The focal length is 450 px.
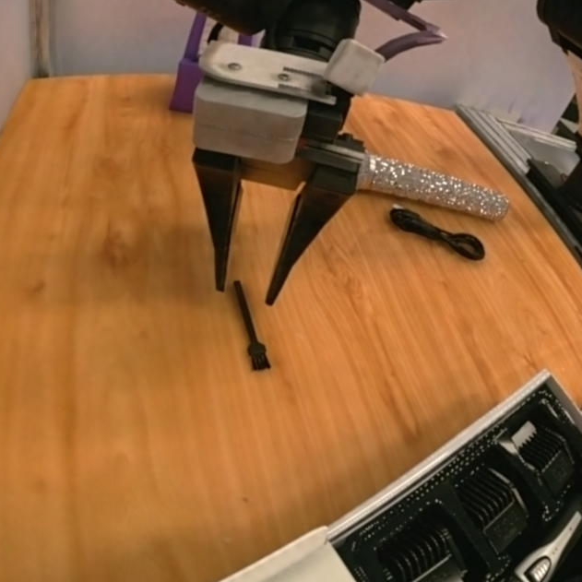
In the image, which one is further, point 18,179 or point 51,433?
point 18,179

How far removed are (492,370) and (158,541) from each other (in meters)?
0.30

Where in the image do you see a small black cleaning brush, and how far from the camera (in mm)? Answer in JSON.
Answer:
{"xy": [259, 348], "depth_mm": 311}

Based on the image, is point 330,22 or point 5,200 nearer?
point 330,22

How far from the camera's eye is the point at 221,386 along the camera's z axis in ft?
0.95

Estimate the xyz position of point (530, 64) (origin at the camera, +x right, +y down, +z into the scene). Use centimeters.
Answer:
(46.7, -46.1, 72.6)

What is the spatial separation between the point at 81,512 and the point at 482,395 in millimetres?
306

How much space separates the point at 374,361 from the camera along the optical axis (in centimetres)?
33.3

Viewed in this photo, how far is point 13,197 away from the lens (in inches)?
14.15

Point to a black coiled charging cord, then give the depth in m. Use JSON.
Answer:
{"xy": [462, 237], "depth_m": 0.457}

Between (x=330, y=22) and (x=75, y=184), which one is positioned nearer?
(x=330, y=22)

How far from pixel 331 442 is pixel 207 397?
0.284 ft

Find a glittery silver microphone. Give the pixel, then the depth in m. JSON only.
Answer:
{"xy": [475, 203], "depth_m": 0.484}

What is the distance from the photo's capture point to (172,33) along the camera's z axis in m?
0.57

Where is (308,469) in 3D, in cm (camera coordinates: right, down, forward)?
(1.1, 11.1, 26.5)

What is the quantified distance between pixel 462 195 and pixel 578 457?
0.32 metres

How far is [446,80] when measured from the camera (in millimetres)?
738

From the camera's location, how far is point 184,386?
0.929ft

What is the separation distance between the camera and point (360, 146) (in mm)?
222

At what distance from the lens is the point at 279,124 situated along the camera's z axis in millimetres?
155
